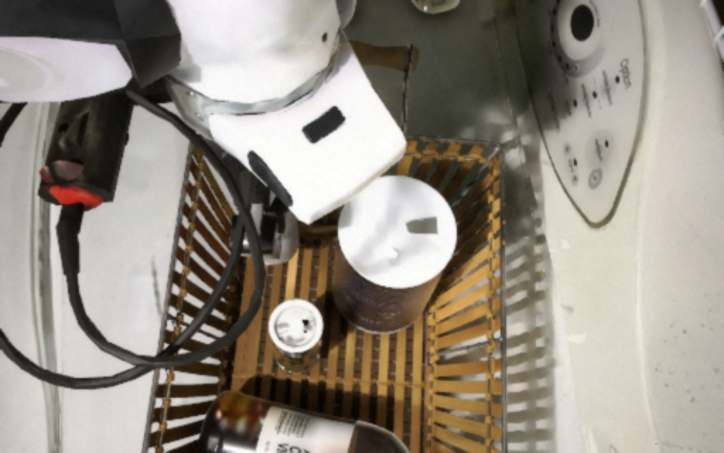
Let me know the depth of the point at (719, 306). 61.8 cm
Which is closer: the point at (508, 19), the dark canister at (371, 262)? the dark canister at (371, 262)
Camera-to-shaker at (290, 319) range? 57.6 cm
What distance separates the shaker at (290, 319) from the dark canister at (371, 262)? 8.1 cm
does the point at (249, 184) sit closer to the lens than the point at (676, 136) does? yep
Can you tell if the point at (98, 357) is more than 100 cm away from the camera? nope
